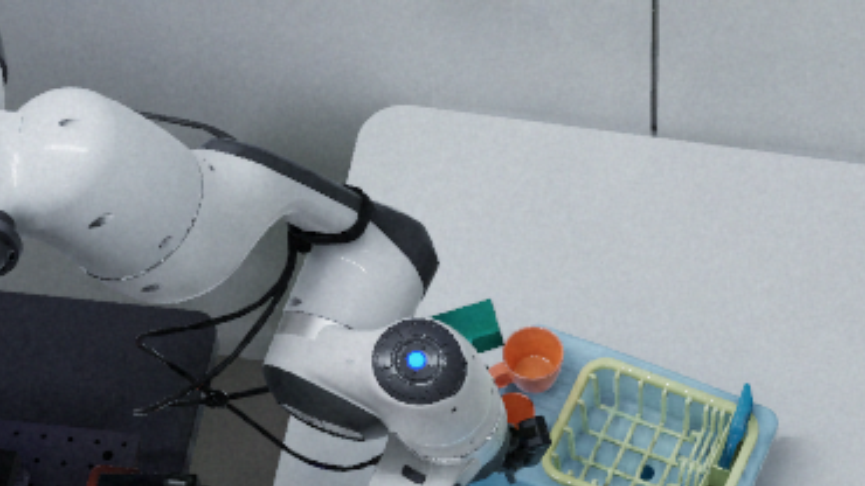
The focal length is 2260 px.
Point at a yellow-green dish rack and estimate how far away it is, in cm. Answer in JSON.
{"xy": [716, 477], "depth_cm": 215.8}
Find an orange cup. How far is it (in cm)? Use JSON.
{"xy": [534, 370], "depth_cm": 217.9}
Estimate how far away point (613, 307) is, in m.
2.34
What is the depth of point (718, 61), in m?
2.31
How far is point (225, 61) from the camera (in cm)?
242.1
